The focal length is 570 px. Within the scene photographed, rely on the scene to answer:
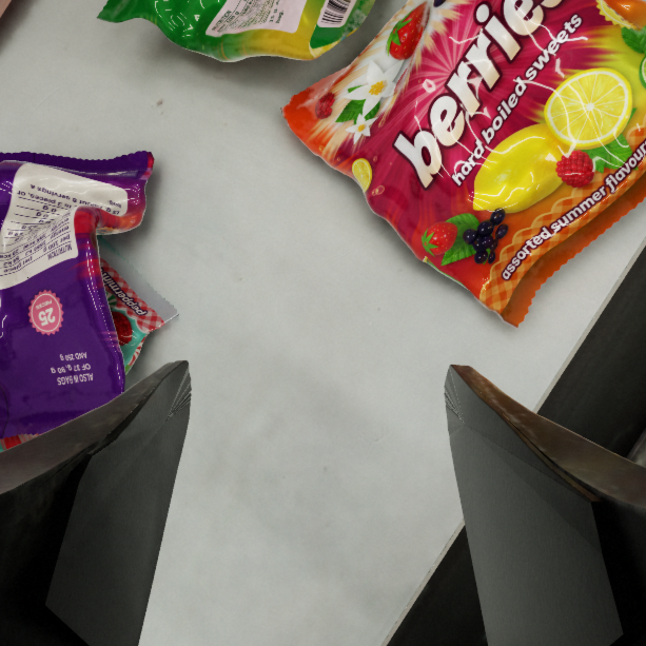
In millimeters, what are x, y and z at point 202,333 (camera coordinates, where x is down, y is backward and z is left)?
(5, -284, 59)

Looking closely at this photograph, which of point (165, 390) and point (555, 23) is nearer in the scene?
point (165, 390)

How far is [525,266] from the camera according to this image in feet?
0.745

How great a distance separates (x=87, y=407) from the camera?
0.849 ft

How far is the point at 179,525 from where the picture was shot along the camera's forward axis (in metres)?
0.270

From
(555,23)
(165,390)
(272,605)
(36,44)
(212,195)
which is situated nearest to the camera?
(165,390)

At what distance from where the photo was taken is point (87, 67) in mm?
342

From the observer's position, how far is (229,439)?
0.269m

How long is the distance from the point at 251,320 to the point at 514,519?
0.633 ft

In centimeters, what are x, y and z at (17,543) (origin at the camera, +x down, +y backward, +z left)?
(2.8, -7.3, 3.9)

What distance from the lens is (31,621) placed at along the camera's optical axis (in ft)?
0.253

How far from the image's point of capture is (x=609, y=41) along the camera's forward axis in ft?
0.684

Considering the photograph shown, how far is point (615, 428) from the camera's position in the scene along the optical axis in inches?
9.21

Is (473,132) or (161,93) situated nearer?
(473,132)

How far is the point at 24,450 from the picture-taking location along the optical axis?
0.088 metres

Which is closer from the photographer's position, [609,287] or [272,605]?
[609,287]

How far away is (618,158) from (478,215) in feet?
0.175

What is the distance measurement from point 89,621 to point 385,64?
226mm

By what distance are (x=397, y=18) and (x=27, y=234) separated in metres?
0.196

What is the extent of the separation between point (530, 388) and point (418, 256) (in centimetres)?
6.9

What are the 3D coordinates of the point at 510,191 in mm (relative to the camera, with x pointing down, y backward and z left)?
(-50, -218, -71)

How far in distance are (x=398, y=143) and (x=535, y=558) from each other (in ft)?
0.576

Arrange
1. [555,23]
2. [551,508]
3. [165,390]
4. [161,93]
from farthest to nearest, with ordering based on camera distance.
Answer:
[161,93] → [555,23] → [165,390] → [551,508]
